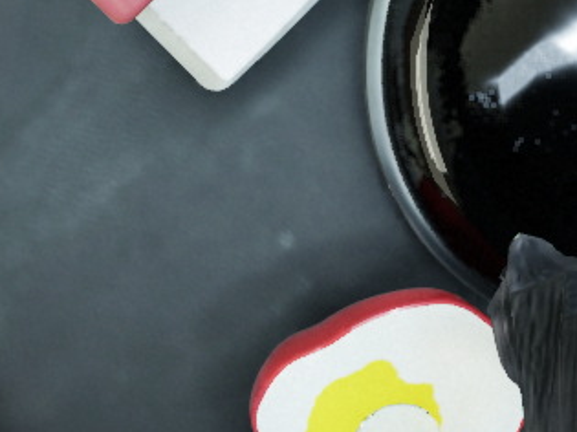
Give the depth of the spot at pixel <257, 213> relative to the camera.
A: 27.6 centimetres B: 18.8 centimetres
A
Which is closest to the camera between the spot at pixel <530, 412> and the spot at pixel <268, 165>?
A: the spot at pixel <268, 165> B: the spot at pixel <530, 412>
B
Straight-line distance, the spot at pixel <530, 412> to the spot at pixel <257, 213>?
A: 36.2 centimetres B: 13.7 centimetres C: 22.3 centimetres
B
is the spot at pixel <96, 143> further away than 20 centimetres from cam
A: No B: Yes
B
How far apart, point to point, are the spot at pixel <96, 143> and the spot at pixel <482, 46>?
A: 7.4 centimetres B: 14.0 centimetres C: 49.4 centimetres D: 26.3 centimetres
A
How far back from the lens is the spot at pixel <156, 368>?
A: 187.7 centimetres B: 100.2 centimetres C: 28.5 centimetres D: 53.5 centimetres
C
Does the gap between the lens and the spot at pixel <482, 46> exceed 39 centimetres?
A: Yes B: No
B
